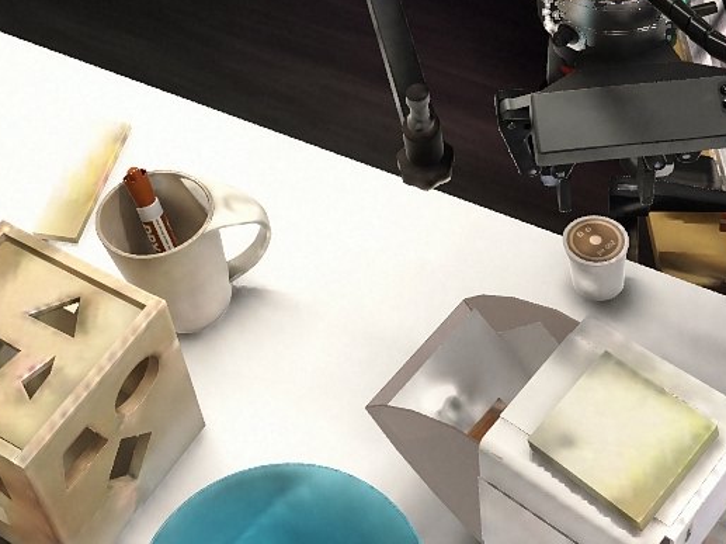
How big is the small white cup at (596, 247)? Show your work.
True size ≈ 6.0 cm
Opposite edges: (596, 216), (596, 300)
Size in the image = 300 - 216 = 84 px
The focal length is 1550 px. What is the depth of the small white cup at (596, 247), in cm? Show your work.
Distance = focal length × true size / size in the image = 1550 × 6.0 / 84 = 110.7 cm
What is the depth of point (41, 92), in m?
1.354
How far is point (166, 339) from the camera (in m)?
1.005
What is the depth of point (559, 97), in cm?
85.8
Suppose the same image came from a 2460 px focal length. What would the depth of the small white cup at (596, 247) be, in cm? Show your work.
Distance = focal length × true size / size in the image = 2460 × 6.0 / 84 = 175.7 cm
